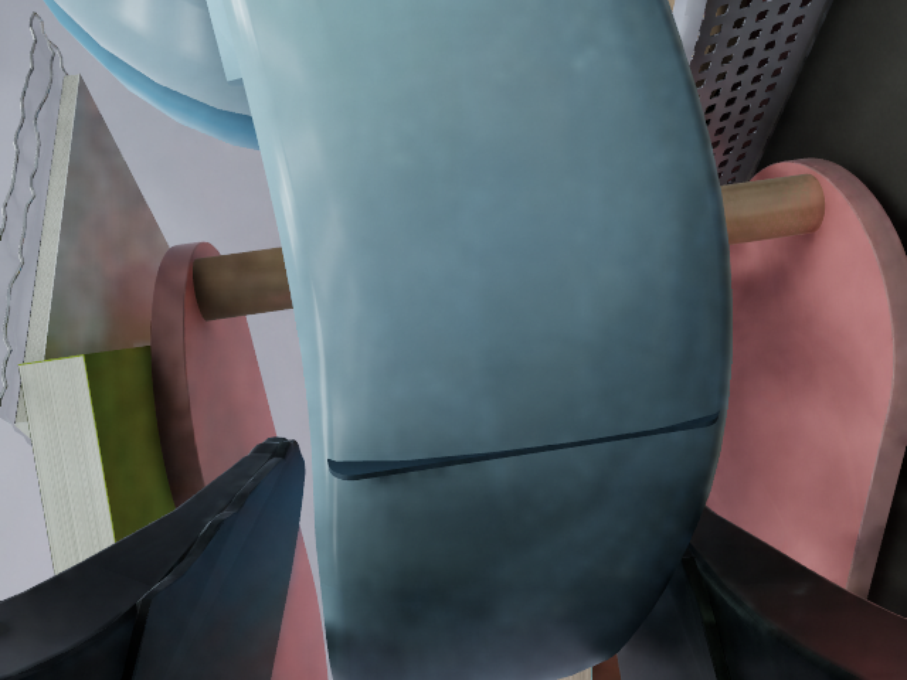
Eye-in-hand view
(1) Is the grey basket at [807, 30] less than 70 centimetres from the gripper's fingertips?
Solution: yep
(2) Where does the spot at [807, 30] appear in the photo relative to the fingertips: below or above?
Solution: above
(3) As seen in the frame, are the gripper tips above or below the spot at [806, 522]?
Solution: above
